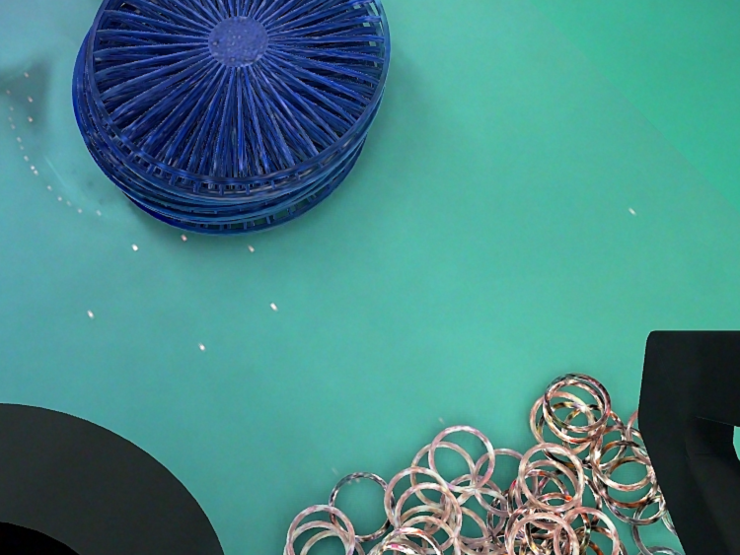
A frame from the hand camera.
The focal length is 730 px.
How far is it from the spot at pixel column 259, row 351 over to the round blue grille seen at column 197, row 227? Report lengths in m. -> 0.070 metres
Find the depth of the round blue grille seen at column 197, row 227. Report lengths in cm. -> 36.7 centimetres
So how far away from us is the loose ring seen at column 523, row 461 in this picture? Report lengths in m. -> 0.328 metres
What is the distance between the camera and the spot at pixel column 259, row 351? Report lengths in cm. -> 35.6 centimetres
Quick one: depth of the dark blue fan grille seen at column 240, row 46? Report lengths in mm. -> 351 millimetres
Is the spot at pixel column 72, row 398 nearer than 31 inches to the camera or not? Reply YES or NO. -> YES
